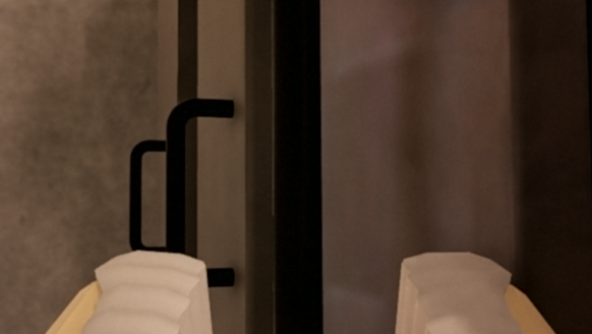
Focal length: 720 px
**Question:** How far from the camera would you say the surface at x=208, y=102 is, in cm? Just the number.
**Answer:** 37.5

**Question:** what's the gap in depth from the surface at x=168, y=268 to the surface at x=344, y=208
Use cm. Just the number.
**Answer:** 9.5

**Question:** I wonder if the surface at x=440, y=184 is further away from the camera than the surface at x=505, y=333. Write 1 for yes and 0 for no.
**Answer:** 1

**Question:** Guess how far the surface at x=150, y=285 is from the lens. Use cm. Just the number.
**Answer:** 10.2

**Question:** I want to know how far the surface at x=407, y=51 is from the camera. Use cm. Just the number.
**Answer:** 16.5

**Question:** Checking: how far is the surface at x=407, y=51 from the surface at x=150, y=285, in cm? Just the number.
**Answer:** 8.9

